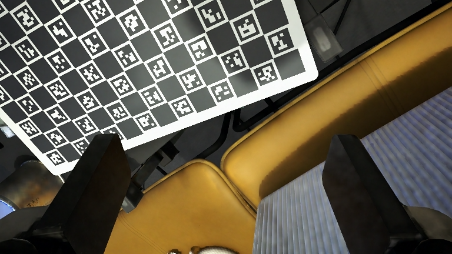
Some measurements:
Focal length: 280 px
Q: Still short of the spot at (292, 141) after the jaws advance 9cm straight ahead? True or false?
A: True.
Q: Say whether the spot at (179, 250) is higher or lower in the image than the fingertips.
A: Lower.
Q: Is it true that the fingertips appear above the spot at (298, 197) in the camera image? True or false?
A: True.
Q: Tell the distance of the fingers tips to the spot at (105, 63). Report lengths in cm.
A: 18.3
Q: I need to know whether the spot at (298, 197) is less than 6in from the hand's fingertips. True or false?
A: False.
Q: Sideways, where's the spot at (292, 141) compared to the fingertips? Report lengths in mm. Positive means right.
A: 86
